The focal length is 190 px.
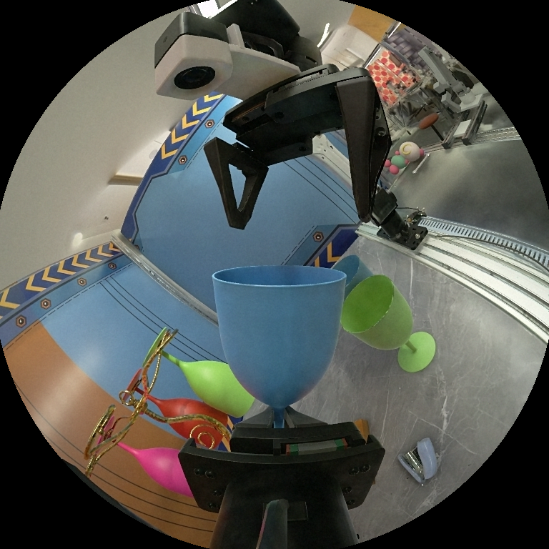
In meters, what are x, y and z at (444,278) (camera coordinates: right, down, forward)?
(0.327, 0.008, 0.272)

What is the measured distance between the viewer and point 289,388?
0.095 meters

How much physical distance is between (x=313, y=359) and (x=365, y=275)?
226 mm

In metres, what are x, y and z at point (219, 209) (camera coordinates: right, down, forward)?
(-0.225, -0.267, 0.750)

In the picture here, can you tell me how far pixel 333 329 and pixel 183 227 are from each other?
0.835 m

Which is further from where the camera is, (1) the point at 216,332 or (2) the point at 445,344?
(1) the point at 216,332

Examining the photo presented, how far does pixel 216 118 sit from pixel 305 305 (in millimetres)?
892

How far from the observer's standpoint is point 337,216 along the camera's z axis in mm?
750

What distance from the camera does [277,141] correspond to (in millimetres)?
142

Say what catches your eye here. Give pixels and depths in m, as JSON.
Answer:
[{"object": "light green wine glass", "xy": [387, 327], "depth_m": 0.180}, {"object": "wine glass rack", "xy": [106, 416], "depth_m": 0.068}, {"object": "blue wine glass", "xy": [296, 342], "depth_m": 0.087}]

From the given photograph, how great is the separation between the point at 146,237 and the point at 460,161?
1288 mm

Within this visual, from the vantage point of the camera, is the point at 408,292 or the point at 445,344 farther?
the point at 408,292

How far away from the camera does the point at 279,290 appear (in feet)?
0.267

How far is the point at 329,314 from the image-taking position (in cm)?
9.2

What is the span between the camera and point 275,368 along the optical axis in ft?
0.294

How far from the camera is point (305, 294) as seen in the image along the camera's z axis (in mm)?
83

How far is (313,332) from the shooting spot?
0.292 feet

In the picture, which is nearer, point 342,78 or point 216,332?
point 342,78
